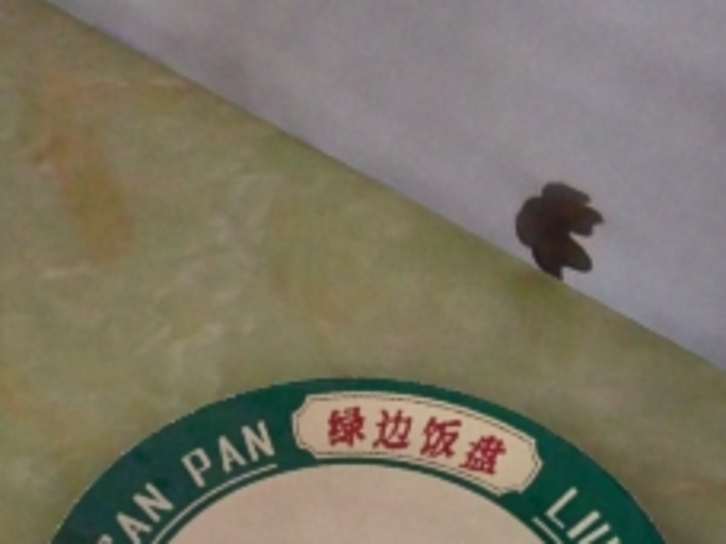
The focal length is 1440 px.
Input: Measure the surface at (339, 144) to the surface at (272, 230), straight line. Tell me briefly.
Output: ~1.9 in
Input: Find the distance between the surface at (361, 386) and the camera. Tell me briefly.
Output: 17.8 in.
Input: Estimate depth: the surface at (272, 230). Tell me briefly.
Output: That's 21.1 in.
